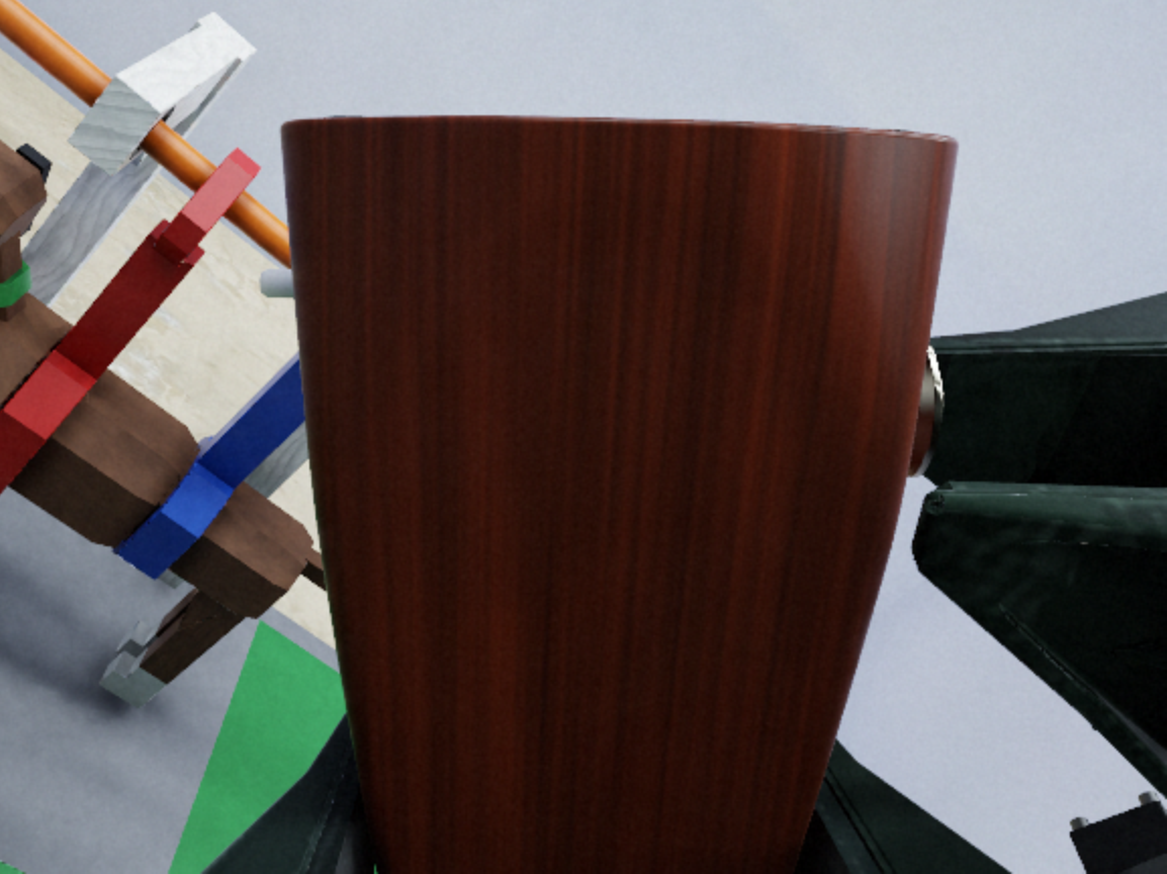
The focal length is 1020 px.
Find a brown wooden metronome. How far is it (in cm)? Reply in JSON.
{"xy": [617, 680], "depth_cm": 14.1}
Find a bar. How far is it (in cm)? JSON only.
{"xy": [71, 69], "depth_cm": 26.9}
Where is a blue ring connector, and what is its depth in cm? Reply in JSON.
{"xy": [162, 533], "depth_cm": 32.2}
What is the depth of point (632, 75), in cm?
65.8
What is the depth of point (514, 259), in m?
0.119
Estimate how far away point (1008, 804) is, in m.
0.695
